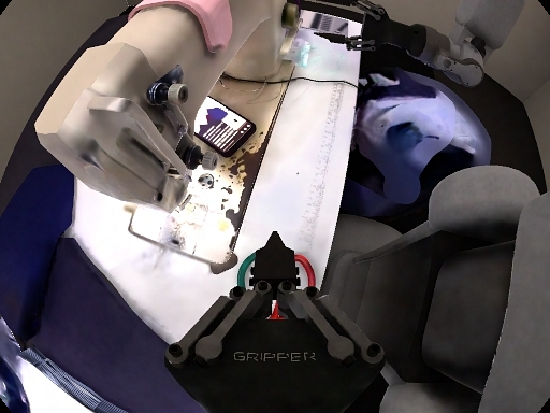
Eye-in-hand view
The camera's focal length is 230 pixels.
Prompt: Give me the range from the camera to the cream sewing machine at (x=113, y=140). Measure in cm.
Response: ~12.5 centimetres

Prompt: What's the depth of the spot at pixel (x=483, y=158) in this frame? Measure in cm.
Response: ~31.5 centimetres

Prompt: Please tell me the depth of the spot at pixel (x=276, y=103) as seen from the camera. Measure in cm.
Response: ~39.4 centimetres

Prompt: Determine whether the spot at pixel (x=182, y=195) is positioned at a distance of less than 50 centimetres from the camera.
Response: yep

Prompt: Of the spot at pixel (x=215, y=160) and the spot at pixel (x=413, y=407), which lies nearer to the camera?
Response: the spot at pixel (x=413, y=407)

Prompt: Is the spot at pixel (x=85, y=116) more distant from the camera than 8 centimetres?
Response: yep

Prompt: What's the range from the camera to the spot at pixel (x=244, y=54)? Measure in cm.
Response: ~35.2 centimetres

